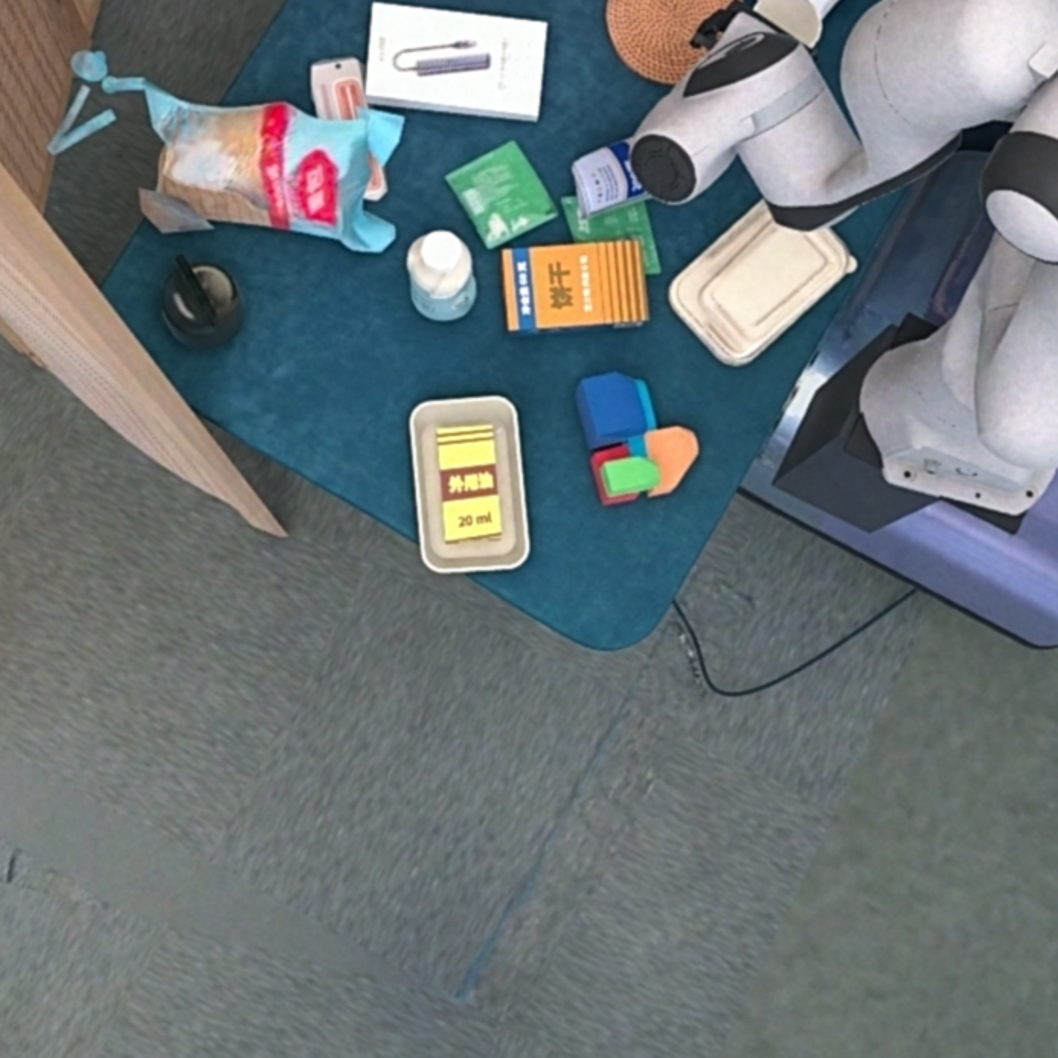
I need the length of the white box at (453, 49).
0.6 ft
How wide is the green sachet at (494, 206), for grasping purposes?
0.3 ft
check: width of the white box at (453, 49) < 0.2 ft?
No
